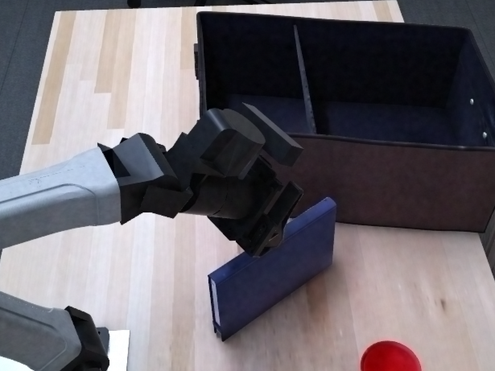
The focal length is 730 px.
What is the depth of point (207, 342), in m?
1.035
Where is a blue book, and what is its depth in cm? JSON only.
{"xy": [302, 249], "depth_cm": 103.9}
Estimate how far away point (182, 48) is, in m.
1.509
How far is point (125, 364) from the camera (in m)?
1.003
